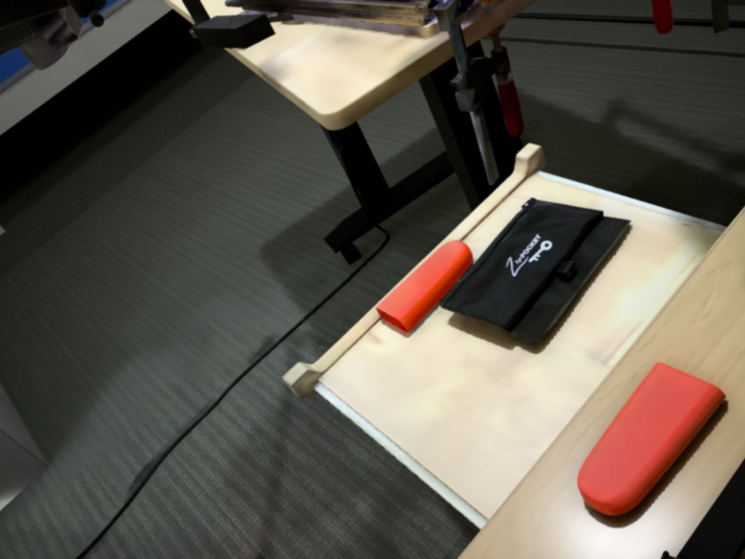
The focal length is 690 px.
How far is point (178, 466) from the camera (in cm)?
166.6
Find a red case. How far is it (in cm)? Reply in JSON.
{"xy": [631, 445], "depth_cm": 41.5}
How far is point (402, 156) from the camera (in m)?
2.209
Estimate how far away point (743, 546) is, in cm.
34.6
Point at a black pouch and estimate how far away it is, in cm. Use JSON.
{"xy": [549, 272], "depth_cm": 63.8}
